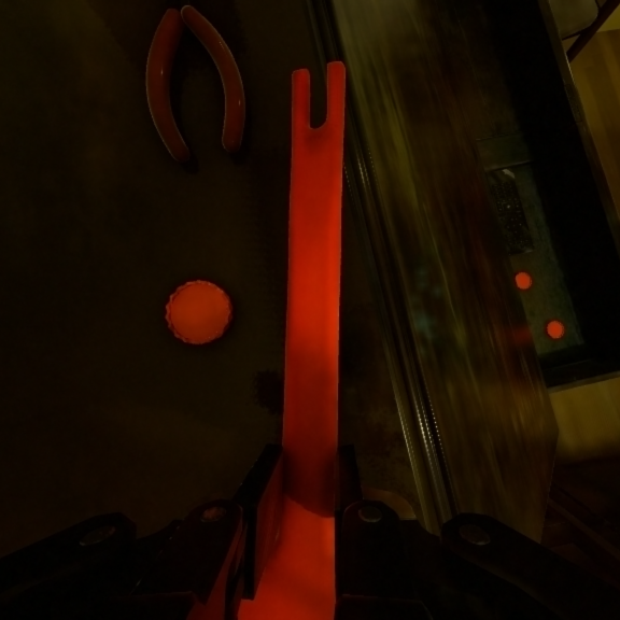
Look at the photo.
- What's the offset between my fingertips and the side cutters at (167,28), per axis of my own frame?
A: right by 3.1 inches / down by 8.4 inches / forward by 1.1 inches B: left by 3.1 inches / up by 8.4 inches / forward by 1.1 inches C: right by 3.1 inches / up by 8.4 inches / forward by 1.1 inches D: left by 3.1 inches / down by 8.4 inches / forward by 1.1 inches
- B
